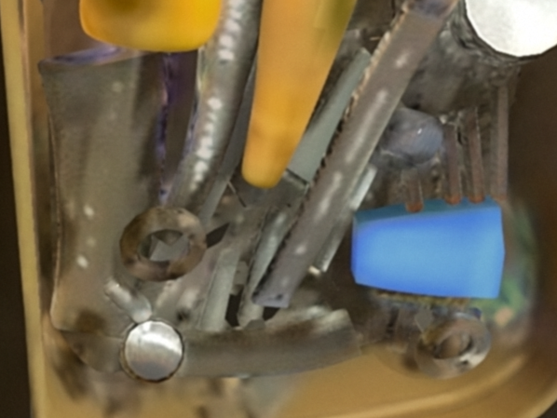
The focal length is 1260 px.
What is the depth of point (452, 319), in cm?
34.7
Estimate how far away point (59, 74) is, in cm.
29.2
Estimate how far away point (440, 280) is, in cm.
34.6
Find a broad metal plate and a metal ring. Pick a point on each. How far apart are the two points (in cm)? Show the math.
Broad metal plate: at (109, 113), depth ~ 30.0 cm
Metal ring: at (183, 217), depth ~ 31.2 cm
Difference in the image plane ~ 3.1 cm
Depth difference = 31.2 - 30.0 = 1.2 cm
Straight-line distance = sqrt(difference in the image plane**2 + depth difference**2) = sqrt(3.1**2 + 1.2**2) = 3.3 cm
